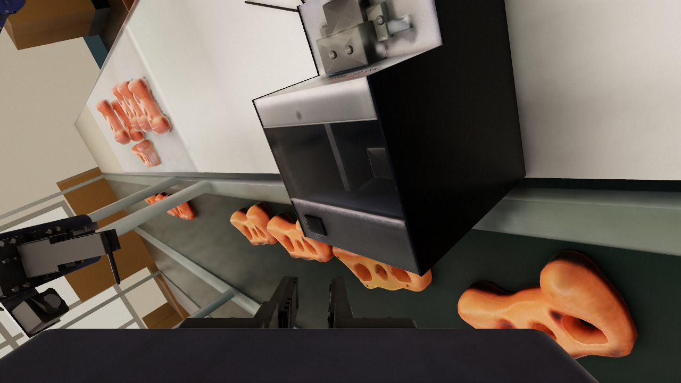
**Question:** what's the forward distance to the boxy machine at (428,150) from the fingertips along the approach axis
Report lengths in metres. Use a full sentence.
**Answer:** The approach depth from the fingertips to the boxy machine at (428,150) is about 0.040 metres.

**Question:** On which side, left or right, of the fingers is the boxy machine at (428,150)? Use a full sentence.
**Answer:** Aligning the TCP with the boxy machine at (428,150) requires a shift to the right.

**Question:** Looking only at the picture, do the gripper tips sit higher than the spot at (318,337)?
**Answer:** Yes.

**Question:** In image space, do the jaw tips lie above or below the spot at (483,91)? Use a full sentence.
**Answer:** In the photo, the jaw tips are below the spot at (483,91).

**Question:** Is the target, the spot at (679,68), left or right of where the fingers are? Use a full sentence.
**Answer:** From the hand's current position, the spot at (679,68) is to the right.

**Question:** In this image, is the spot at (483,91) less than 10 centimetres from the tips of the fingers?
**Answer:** No.

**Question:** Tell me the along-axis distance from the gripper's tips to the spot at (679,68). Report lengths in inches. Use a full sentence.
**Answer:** Ignoring sideways offset, the spot at (679,68) is ahead of the fingertips along the tool axis by 1.5 inches.

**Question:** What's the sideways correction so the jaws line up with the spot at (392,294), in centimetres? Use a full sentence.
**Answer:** Lining my fingers up with the spot at (392,294) takes a sideways move of 9.0 centimetres to the right.

